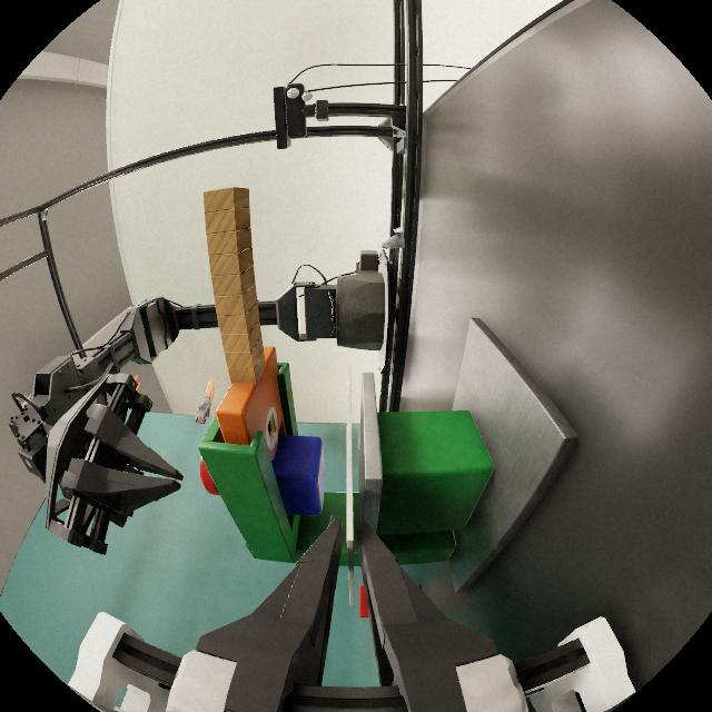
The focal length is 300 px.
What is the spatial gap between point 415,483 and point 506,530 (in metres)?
0.056

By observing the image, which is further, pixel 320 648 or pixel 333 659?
pixel 333 659

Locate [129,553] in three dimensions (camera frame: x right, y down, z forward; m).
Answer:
(-0.518, 0.452, 0.447)

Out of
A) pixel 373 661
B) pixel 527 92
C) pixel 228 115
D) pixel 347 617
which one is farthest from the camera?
pixel 228 115

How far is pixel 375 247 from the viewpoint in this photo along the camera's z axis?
0.809 metres

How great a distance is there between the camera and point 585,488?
0.083 metres

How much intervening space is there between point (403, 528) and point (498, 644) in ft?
0.343

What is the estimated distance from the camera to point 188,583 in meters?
0.427

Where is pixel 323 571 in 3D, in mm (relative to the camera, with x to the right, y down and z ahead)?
(-11, 73, 84)

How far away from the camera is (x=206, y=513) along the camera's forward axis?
1.899 ft

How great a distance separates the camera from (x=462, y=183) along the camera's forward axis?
0.210 m

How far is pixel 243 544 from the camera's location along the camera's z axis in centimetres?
52.6

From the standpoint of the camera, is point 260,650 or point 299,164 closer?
point 260,650

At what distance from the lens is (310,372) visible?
3.410 ft

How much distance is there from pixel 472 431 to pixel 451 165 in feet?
0.756

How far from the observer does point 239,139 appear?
452mm

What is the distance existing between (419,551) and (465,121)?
0.335 meters
